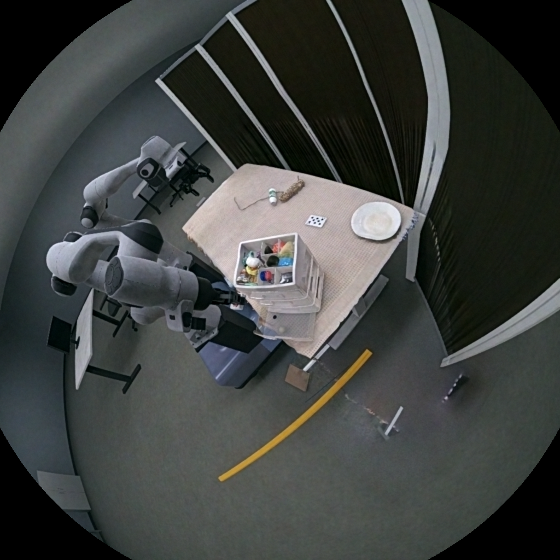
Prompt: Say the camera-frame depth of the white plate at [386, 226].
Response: 29.4 inches.

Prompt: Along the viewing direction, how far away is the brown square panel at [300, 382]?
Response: 51.9 inches.

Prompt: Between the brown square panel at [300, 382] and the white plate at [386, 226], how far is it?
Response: 42.6 inches.

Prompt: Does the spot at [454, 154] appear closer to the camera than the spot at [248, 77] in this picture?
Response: Yes.

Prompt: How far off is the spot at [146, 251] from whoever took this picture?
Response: 15.3 inches.

